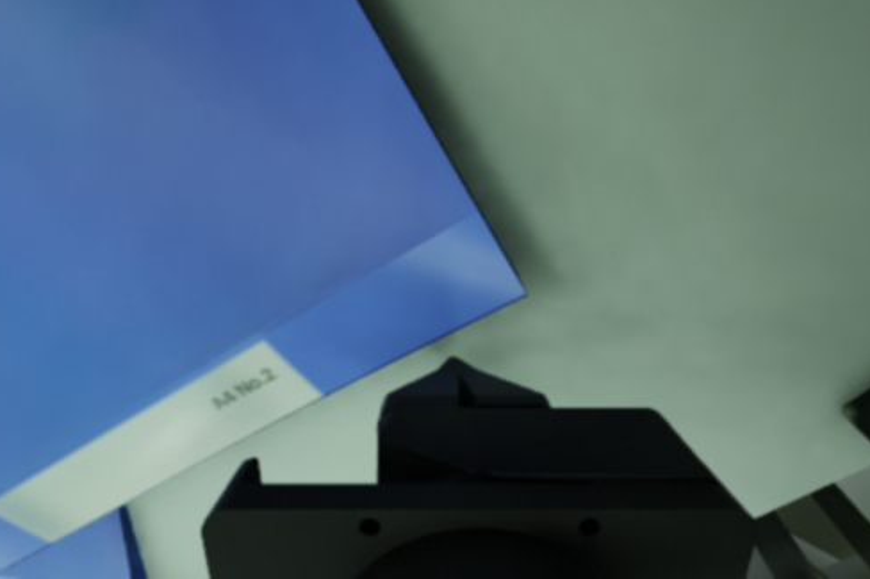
Should the jaws be shifted right to match up with point 751,399? Answer: Yes
How far ahead of your fingertips is point 751,399, counting only the way the gripper faces, in m? Answer: 0.016 m
Along the tool's pointing axis, how far past the tip is point 648,346, in m? Answer: 0.006 m
Sideways move to line up with point 648,346, please. (Unit: m) Answer: 0.090 m right
